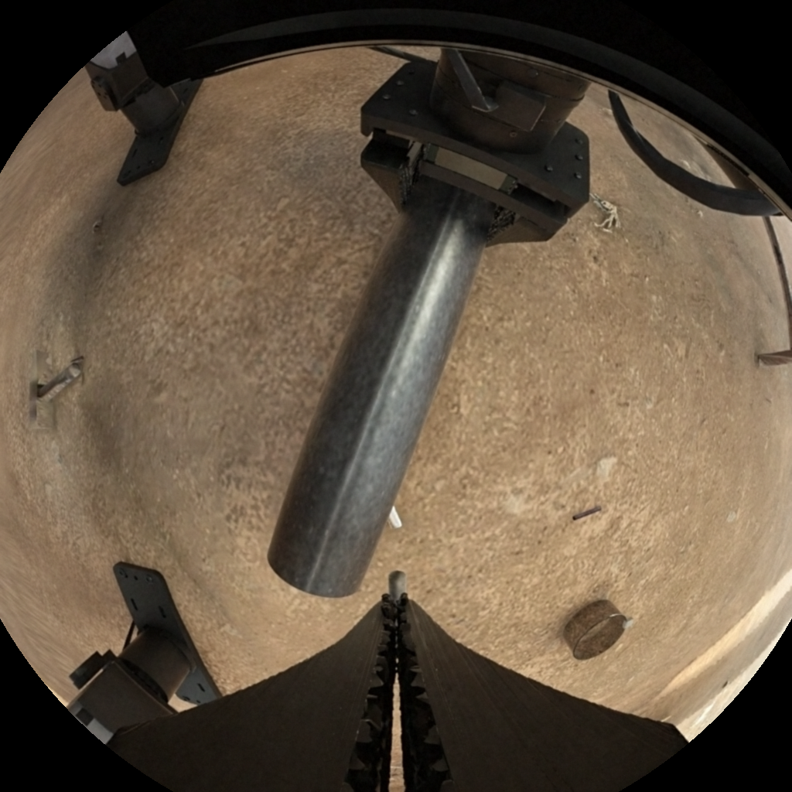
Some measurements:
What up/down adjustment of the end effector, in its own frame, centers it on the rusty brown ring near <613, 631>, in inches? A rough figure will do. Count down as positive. 7
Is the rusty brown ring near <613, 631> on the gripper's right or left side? right
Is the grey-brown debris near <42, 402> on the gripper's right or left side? left
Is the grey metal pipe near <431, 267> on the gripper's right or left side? right
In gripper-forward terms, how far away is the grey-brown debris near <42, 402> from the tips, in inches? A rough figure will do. 4
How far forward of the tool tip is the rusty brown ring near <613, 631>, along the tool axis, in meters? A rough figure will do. 0.12
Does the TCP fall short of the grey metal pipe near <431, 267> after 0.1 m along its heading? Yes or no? no
